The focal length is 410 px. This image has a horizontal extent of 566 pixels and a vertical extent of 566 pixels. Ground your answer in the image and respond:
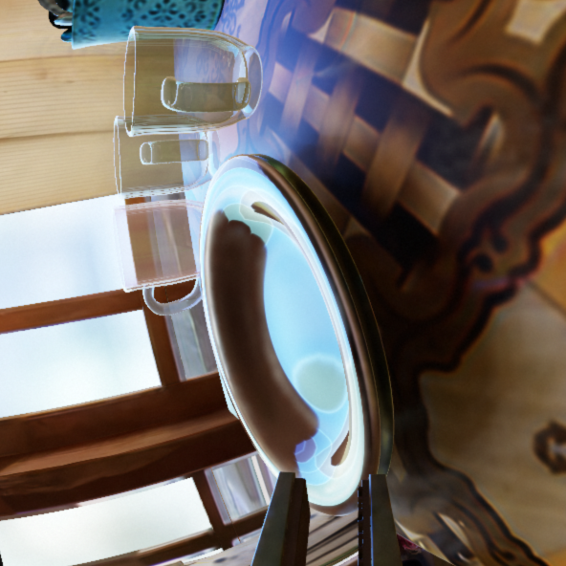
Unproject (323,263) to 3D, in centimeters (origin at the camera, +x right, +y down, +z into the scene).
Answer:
(1.5, -0.7, 15.4)

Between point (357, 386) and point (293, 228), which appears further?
point (293, 228)

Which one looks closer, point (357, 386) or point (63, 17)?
point (357, 386)

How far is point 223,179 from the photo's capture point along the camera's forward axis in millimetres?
240

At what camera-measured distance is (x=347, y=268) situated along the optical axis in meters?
0.152

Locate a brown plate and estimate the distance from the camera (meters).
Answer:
[282,393], 0.294 meters

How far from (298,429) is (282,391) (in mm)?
33

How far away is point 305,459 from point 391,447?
10.6 centimetres

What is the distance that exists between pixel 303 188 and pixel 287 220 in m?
0.016

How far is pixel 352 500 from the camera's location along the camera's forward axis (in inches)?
7.07

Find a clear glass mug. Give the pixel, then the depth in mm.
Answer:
[190, 77], 229 mm

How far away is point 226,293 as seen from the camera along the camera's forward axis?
31.3 cm

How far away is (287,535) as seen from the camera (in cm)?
9.1

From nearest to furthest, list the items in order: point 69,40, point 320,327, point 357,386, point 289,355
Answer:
point 357,386, point 320,327, point 289,355, point 69,40

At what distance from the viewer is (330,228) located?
0.158 m

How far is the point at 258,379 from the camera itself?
310 millimetres

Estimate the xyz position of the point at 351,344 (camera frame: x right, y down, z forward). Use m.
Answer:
(0.025, 0.023, 0.149)

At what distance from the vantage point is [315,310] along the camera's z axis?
0.761ft

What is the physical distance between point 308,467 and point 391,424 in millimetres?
109
